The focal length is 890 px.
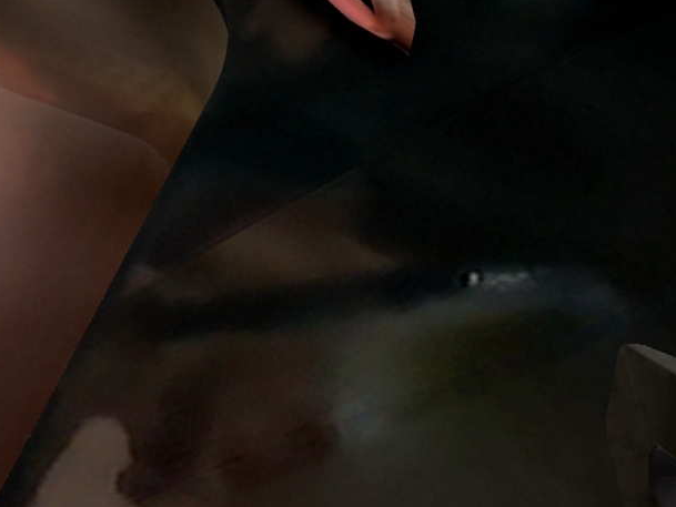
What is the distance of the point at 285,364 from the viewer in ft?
0.95

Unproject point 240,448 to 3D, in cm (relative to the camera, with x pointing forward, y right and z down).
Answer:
(27.9, -3.1, 6.1)

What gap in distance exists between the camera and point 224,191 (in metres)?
0.32

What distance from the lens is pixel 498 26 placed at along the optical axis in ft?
1.14

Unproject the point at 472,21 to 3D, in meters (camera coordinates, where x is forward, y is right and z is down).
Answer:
(0.349, 0.052, -0.090)

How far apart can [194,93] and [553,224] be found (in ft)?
0.73

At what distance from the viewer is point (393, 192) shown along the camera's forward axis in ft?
1.04

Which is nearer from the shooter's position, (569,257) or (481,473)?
(481,473)

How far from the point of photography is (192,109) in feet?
1.53

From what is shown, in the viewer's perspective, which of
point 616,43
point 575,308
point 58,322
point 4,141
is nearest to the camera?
point 575,308

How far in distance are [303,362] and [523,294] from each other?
0.255 feet

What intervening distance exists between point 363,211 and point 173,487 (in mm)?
113

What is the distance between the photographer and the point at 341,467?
0.911ft

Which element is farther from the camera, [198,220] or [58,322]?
[58,322]

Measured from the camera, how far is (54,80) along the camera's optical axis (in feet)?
1.58

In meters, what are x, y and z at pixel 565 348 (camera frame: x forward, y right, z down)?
(0.296, 0.075, 0.031)

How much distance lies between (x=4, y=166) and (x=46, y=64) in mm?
61

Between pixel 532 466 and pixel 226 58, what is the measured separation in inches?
7.22

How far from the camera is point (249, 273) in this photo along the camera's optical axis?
11.92 inches

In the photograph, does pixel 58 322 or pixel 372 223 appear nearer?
pixel 372 223

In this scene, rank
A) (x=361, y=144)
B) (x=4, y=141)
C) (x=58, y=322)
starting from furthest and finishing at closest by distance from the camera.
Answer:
(x=4, y=141), (x=58, y=322), (x=361, y=144)

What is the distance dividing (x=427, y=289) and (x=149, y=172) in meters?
0.21

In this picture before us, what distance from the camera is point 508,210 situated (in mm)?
316
